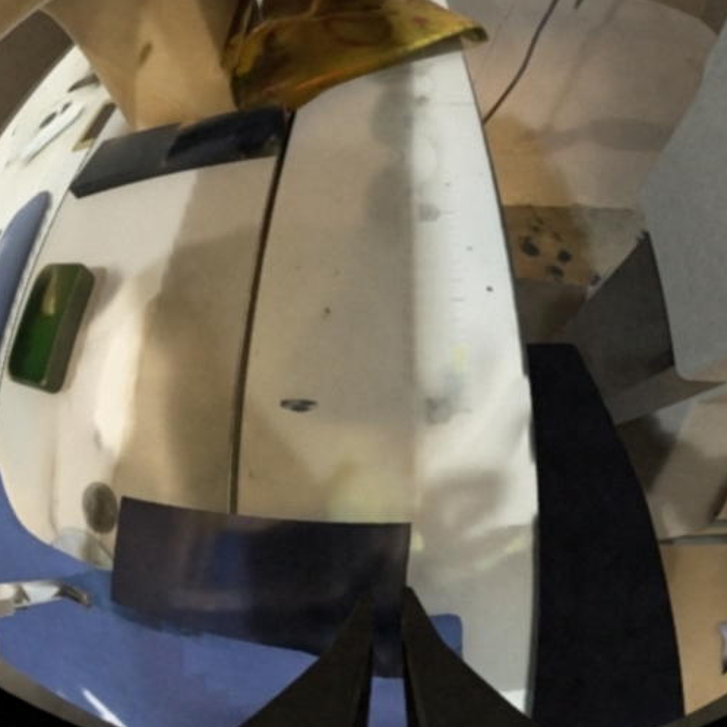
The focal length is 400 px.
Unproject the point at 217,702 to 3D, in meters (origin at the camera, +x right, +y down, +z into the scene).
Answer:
(-0.067, 0.152, 0.123)

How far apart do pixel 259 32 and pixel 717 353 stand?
0.34 metres

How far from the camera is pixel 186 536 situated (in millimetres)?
145

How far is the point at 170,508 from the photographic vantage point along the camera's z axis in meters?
0.15

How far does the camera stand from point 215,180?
20.5cm

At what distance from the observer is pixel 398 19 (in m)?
0.21

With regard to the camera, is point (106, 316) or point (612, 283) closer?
point (106, 316)

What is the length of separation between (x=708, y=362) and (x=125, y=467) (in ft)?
1.04

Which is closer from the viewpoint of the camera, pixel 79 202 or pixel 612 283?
pixel 79 202

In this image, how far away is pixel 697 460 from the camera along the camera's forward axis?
0.42 meters

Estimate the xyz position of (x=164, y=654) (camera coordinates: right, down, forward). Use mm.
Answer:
(-92, 134, 131)

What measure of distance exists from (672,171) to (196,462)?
1.093ft

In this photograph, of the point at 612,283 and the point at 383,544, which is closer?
the point at 383,544

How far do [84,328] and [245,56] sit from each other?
191mm

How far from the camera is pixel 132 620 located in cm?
13.6

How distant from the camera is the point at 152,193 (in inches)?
8.20

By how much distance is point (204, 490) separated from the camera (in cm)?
15.4
